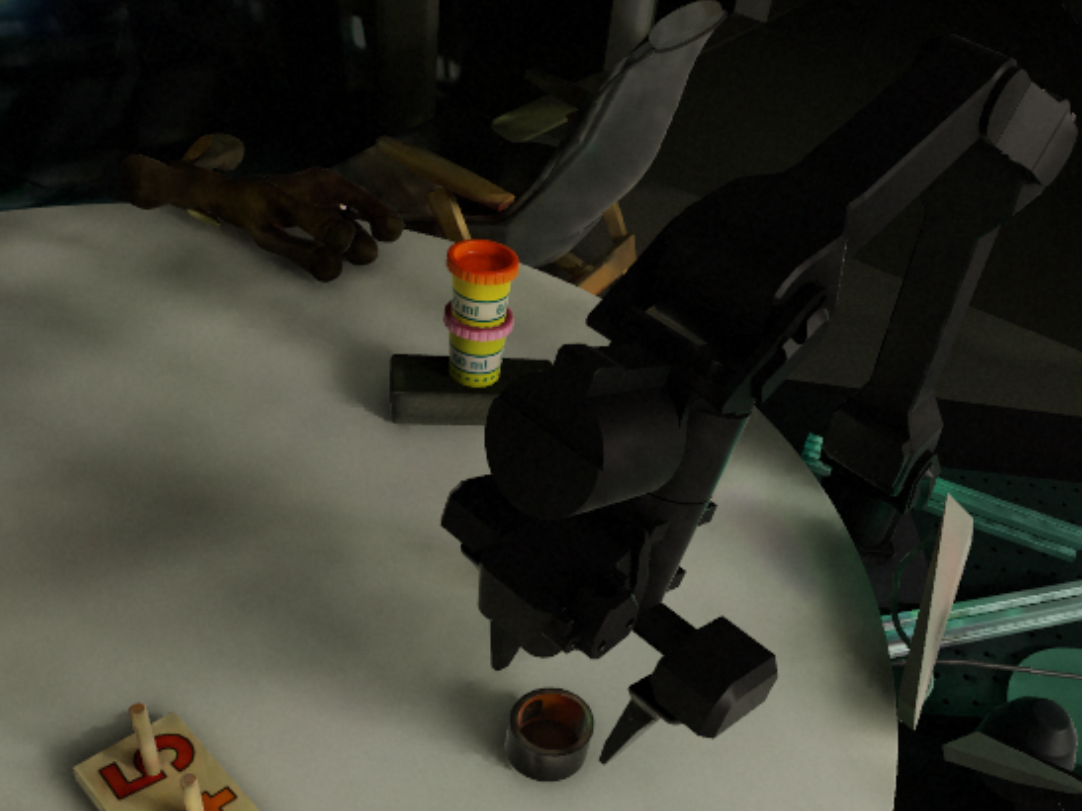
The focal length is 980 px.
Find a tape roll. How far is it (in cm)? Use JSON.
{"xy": [525, 707], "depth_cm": 54.8}
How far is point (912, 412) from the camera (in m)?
0.714
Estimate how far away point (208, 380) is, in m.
0.733
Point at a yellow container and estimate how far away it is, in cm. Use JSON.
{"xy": [481, 297], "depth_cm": 68.9}
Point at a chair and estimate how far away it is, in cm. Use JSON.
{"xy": [568, 194], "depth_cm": 222.3}
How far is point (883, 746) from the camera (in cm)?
60.5
